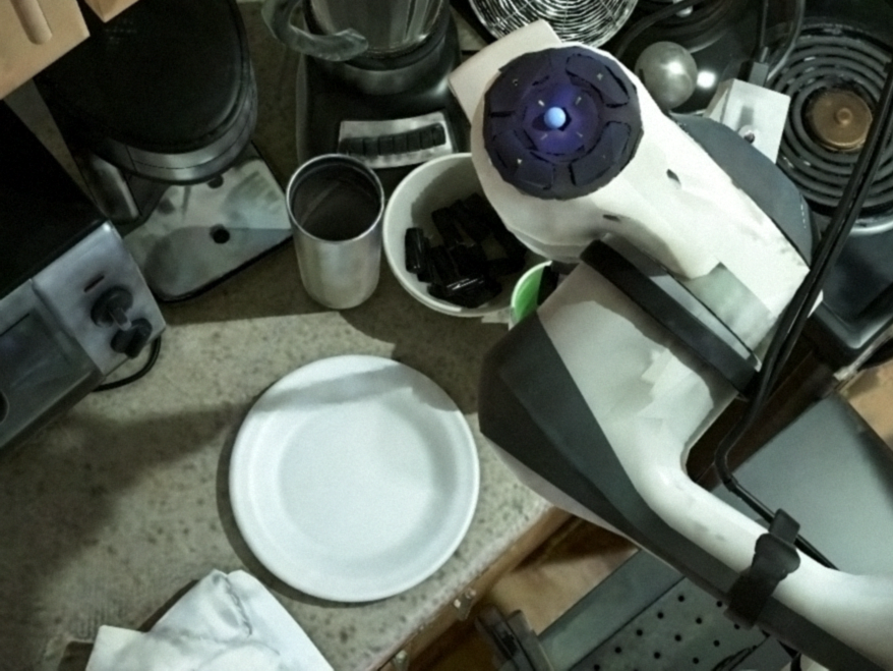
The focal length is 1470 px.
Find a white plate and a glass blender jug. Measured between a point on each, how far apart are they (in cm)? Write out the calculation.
White plate: at (385, 480), depth: about 132.4 cm
Glass blender jug: at (347, 20), depth: about 122.9 cm
Offset in the image plane: about 39.6 cm
Depth offset = 132.4 - 122.9 = 9.5 cm
Straight-line distance = sqrt(offset in the image plane^2 + depth offset^2) = sqrt(39.6^2 + 9.5^2) = 40.7 cm
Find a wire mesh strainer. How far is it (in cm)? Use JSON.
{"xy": [629, 9], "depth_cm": 122.1}
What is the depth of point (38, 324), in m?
1.171
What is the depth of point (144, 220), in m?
1.375
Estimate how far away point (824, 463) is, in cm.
143.2
